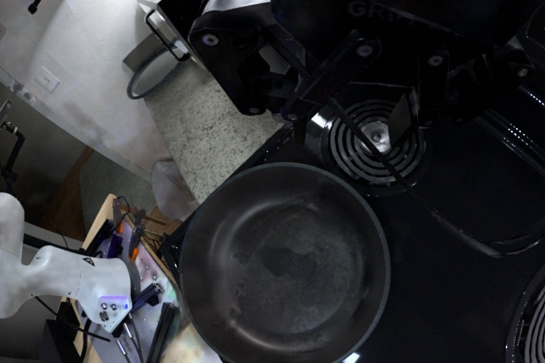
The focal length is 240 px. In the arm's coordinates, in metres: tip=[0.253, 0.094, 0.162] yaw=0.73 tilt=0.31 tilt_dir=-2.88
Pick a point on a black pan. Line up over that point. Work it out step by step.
Black pan: at (293, 269)
Going straight down, the gripper lands at: (358, 206)
Gap right in the picture ≈ -0.087 m
Gap up in the picture ≈ -0.087 m
Picture right, in the arm's axes = (cos(yaw), sin(yaw)) = (cos(0.73), sin(0.73)) = (0.745, 0.667)
Picture up, in the arm's axes = (-sin(yaw), cos(yaw)) = (-0.667, 0.745)
Move = gap right × picture right + gap up × picture up = -0.087 × (0.745, 0.667) + (-0.087) × (-0.667, 0.745) = (-0.007, -0.123) m
New position = tip + move = (0.253, 0.094) + (-0.007, -0.123) = (0.246, -0.029) m
Distance to move = √((-0.007)² + (-0.123)²) = 0.123 m
Lined up to begin with (within 0.02 m)? 0.123 ≥ 0.02, so no
